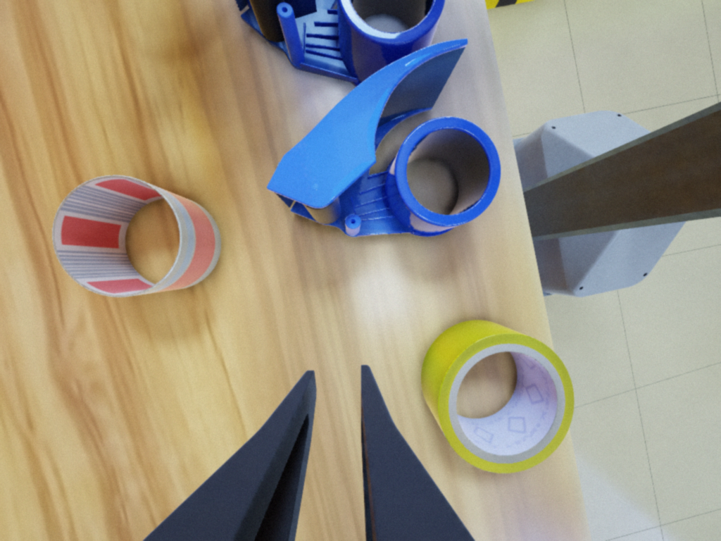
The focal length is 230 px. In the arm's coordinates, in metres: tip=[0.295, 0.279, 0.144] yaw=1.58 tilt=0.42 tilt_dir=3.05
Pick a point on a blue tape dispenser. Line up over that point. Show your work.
Blue tape dispenser: at (361, 208)
Going straight down, the gripper lands at: (344, 319)
Error right in the picture: about 0.015 m
Error up in the picture: about 0.094 m
Picture right, in the arm's axes = (cos(yaw), sin(yaw)) = (cos(1.58), sin(1.58)) = (-0.009, 1.000)
Picture up, in the arm's axes = (-sin(yaw), cos(yaw)) = (-1.000, -0.009)
Move = error right * picture right + error up * picture up = 0.015 * (-0.009, 1.000) + 0.094 * (-1.000, -0.009) = (-0.094, 0.014) m
Target = tip + move = (0.295, 0.279) + (-0.094, 0.014) = (0.201, 0.293) m
Distance to move = sqrt((-0.094)^2 + 0.014^2) = 0.095 m
Lined up before moving (within 0.02 m)? 0.095 >= 0.02, so no
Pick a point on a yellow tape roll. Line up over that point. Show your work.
Yellow tape roll: at (500, 437)
Going straight down, the gripper lands at: (344, 319)
Error right in the picture: about 0.126 m
Error up in the picture: about -0.091 m
Picture right, in the arm's axes = (cos(yaw), sin(yaw)) = (cos(1.58), sin(1.58)) = (-0.009, 1.000)
Picture up, in the arm's axes = (-sin(yaw), cos(yaw)) = (-1.000, -0.009)
Move = error right * picture right + error up * picture up = 0.126 * (-0.009, 1.000) + (-0.091) * (-1.000, -0.009) = (0.090, 0.127) m
Target = tip + move = (0.295, 0.279) + (0.090, 0.127) = (0.385, 0.406) m
Distance to move = sqrt(0.090^2 + 0.127^2) = 0.156 m
Lined up before moving (within 0.02 m)? 0.156 >= 0.02, so no
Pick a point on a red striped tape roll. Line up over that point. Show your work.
Red striped tape roll: at (83, 248)
Going straight down, the gripper lands at: (344, 319)
Error right in the picture: about -0.180 m
Error up in the picture: about 0.058 m
Picture right, in the arm's axes = (cos(yaw), sin(yaw)) = (cos(1.58), sin(1.58)) = (-0.009, 1.000)
Picture up, in the arm's axes = (-sin(yaw), cos(yaw)) = (-1.000, -0.009)
Move = error right * picture right + error up * picture up = -0.180 * (-0.009, 1.000) + 0.058 * (-1.000, -0.009) = (-0.056, -0.181) m
Target = tip + move = (0.295, 0.279) + (-0.056, -0.181) = (0.239, 0.098) m
Distance to move = sqrt((-0.056)^2 + (-0.181)^2) = 0.189 m
Lined up before moving (within 0.02 m)? 0.189 >= 0.02, so no
